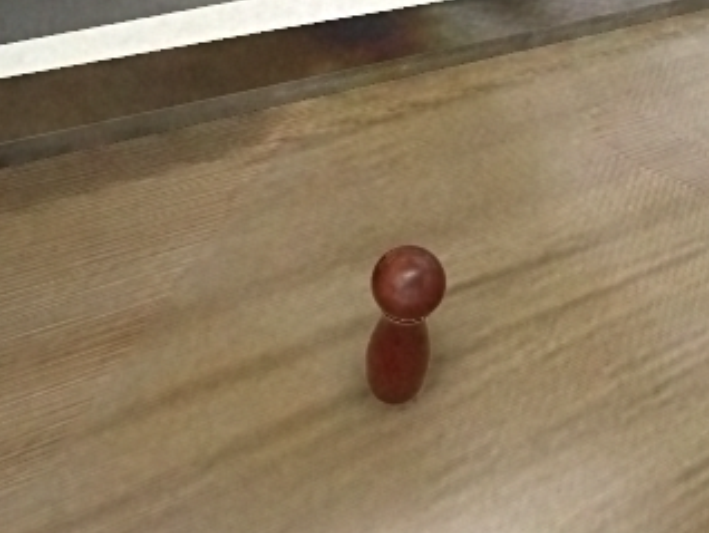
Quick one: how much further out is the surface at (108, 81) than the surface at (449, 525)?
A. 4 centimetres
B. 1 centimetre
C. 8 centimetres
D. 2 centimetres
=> C
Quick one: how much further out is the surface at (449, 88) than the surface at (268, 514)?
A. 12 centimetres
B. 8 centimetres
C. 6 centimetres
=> B
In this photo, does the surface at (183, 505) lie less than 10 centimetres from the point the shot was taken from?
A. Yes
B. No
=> B
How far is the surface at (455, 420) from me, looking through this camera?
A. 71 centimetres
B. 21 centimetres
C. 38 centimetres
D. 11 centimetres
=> B
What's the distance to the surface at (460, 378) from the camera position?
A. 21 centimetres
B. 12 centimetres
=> A
